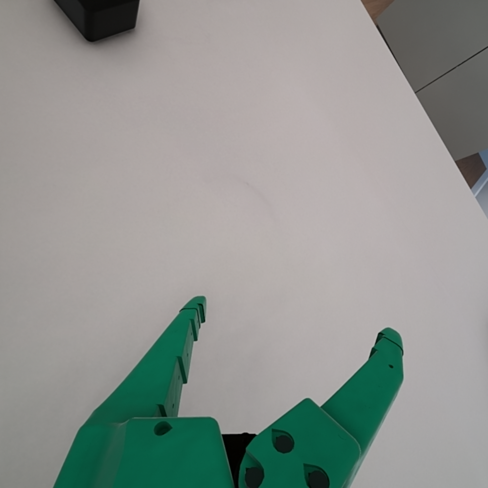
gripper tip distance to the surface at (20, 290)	12.8 cm
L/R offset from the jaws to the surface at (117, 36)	8.9 cm to the left
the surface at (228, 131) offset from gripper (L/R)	0.8 cm to the left
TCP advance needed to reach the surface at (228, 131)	15.8 cm
